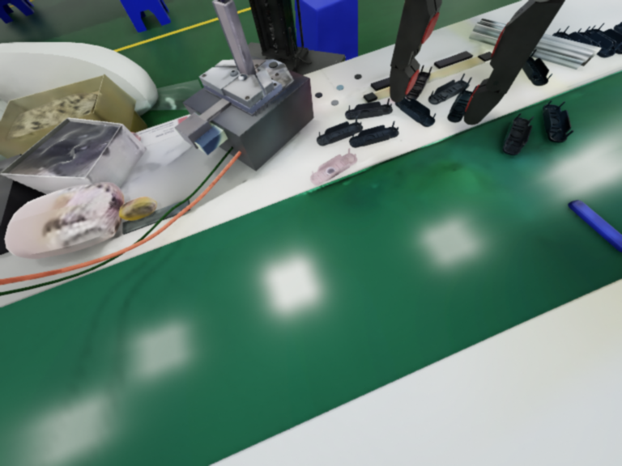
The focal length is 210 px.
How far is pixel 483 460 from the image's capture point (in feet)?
0.678

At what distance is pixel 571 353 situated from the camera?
23.4 centimetres

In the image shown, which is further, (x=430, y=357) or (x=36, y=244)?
(x=36, y=244)

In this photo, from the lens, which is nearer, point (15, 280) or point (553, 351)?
point (15, 280)

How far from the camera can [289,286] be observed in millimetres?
300

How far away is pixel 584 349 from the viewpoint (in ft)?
0.769

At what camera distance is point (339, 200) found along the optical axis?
1.150 ft

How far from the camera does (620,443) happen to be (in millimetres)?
202

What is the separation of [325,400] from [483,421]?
0.163 meters

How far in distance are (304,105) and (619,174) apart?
49.9 centimetres

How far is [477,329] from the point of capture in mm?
256

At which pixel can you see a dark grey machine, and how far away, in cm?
[245, 101], 31.0 cm

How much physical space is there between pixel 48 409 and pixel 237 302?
260 mm

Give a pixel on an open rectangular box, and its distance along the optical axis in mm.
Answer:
(81, 150), 372 mm

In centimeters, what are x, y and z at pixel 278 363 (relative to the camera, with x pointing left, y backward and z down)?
(4.0, -26.2, 16.1)

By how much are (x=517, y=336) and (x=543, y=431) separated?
0.085 m

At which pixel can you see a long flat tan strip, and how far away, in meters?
(466, 65), 0.452 meters

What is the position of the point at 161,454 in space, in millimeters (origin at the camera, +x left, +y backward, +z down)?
(166, -237, 246)

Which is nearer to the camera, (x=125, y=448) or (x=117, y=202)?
(x=125, y=448)

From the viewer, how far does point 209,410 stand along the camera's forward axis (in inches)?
9.81
